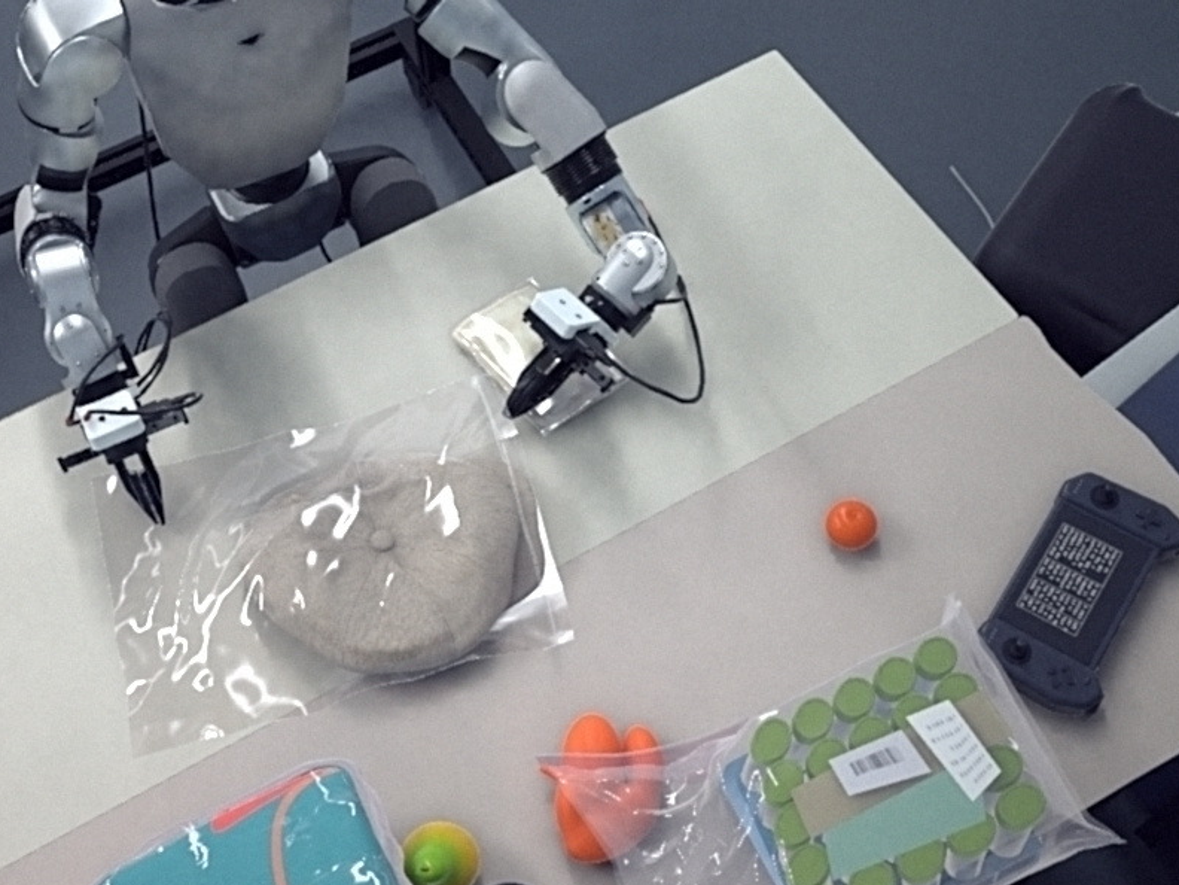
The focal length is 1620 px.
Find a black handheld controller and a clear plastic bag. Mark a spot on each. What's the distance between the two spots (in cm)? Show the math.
Black handheld controller: at (1053, 657), depth ~ 134.8 cm
Clear plastic bag: at (232, 622), depth ~ 140.3 cm
Gap in the image plane ~ 68.9 cm
Depth gap = 140.3 - 134.8 = 5.5 cm
Straight-line distance = sqrt(gap in the image plane**2 + depth gap**2) = sqrt(68.9**2 + 5.5**2) = 69.1 cm
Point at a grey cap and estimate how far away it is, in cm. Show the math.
Pixel: (417, 642)
Edge pixels: (351, 655), (437, 644)
Size in pixels = sqrt((437 - 351)**2 + (655 - 644)**2) = 87 px
Actual size ~ 7.3 cm
Depth = focal length * actual size / size in pixels = 1620 * 7.3 / 87 = 135.9 cm
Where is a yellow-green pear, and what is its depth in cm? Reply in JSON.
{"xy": [427, 866], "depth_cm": 125.0}
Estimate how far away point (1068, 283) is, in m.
2.08
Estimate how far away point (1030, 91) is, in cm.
257.8
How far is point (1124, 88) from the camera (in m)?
2.21
